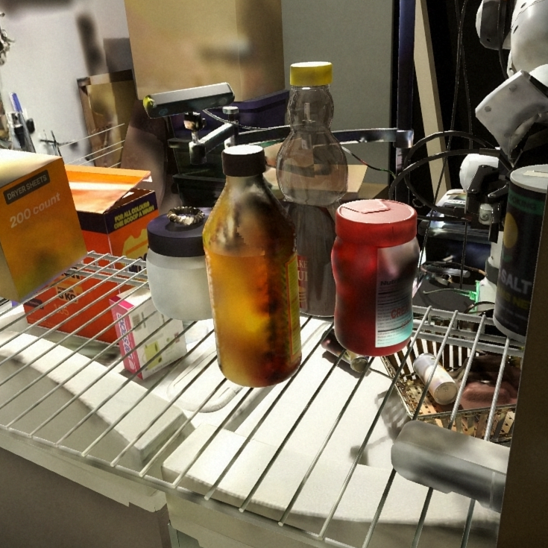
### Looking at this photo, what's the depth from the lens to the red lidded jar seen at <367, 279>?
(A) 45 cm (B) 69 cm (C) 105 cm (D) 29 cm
A

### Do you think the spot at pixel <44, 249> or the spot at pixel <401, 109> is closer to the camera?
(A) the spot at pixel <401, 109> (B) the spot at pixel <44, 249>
B

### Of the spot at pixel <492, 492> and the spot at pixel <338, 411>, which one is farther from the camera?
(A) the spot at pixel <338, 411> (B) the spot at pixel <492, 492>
A

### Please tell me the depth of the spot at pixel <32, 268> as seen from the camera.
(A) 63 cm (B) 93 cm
A

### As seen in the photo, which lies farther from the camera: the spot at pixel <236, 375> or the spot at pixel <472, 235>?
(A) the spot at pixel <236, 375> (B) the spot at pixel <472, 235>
B

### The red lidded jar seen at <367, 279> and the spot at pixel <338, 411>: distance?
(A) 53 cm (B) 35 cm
A

